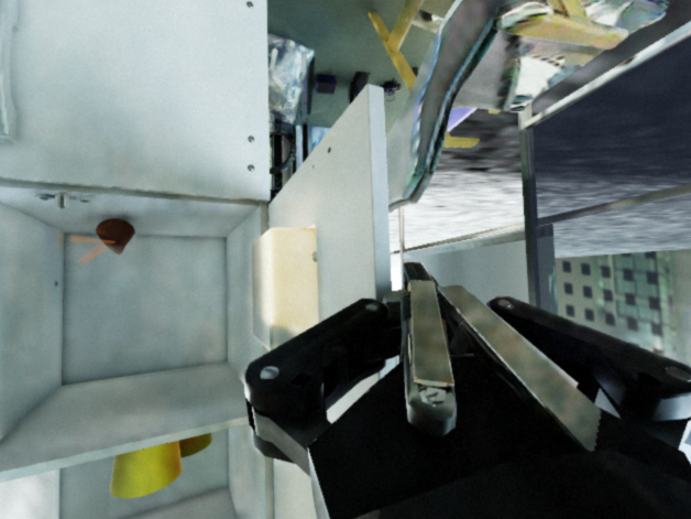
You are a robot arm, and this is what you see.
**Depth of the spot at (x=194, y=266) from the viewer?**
58.6 centimetres

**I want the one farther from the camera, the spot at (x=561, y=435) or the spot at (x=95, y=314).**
the spot at (x=95, y=314)

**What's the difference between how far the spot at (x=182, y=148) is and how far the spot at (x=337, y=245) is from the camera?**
14.3 centimetres

